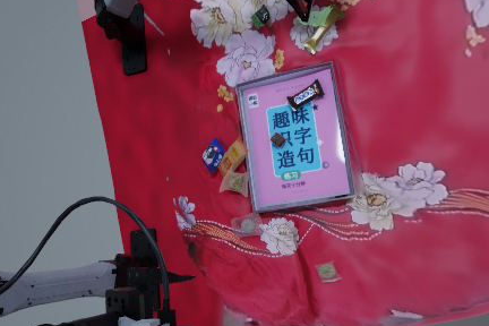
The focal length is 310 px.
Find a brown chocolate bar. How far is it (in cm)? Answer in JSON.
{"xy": [308, 91], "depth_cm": 71.2}
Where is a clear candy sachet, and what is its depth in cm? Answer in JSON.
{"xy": [250, 226], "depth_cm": 70.7}
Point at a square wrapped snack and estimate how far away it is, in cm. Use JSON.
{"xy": [233, 182], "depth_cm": 71.8}
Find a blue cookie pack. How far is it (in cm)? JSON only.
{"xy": [215, 149], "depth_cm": 72.8}
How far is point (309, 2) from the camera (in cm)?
64.7
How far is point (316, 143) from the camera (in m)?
0.713
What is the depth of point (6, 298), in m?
0.458
